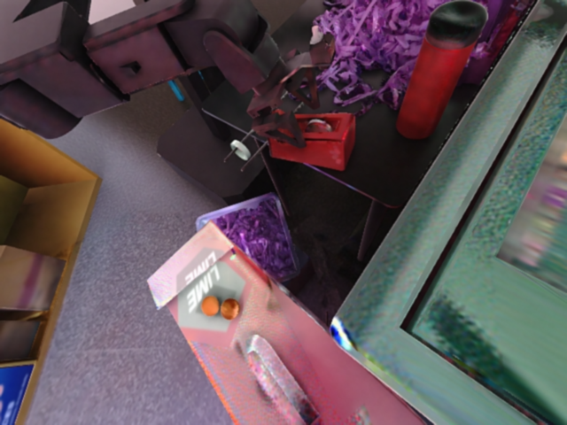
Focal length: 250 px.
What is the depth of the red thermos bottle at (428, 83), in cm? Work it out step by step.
True span ≈ 14.9 cm
Edges: (404, 137), (445, 49)
Span in the image = √((445 − 404)² + (137 − 49)²) = 97 px
Distance from the camera = focal length × true span / span in the image = 250 × 14.9 / 97 = 38.4 cm
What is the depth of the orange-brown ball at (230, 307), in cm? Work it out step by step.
True span ≈ 2.2 cm
Edges: (230, 298), (230, 320)
Span in the image = 320 − 298 = 22 px
Distance from the camera = focal length × true span / span in the image = 250 × 2.2 / 22 = 25.0 cm
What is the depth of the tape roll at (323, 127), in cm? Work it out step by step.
True span ≈ 3.8 cm
Edges: (306, 126), (330, 126)
Span in the image = 330 − 306 = 24 px
Distance from the camera = focal length × true span / span in the image = 250 × 3.8 / 24 = 39.6 cm
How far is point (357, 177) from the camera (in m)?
0.432
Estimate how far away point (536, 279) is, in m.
0.183
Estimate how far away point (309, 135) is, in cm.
41.4
